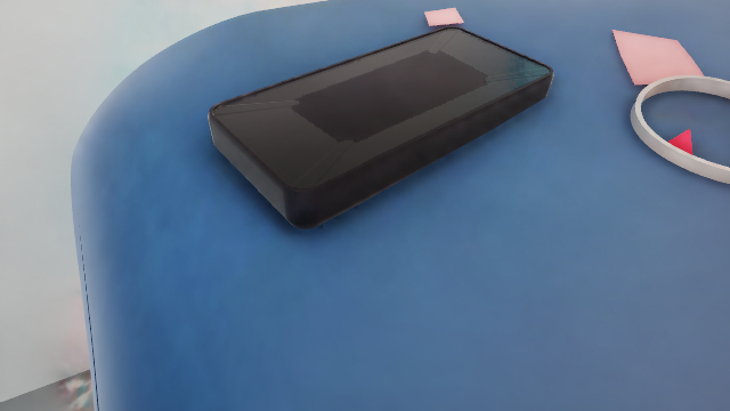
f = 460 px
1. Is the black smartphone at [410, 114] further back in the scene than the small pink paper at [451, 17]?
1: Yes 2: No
2: No
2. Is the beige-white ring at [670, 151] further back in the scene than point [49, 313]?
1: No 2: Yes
1: No
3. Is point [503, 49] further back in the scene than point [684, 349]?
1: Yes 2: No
1: Yes
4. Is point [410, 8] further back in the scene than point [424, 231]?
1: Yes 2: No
1: Yes
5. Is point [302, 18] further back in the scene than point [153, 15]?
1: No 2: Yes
1: No
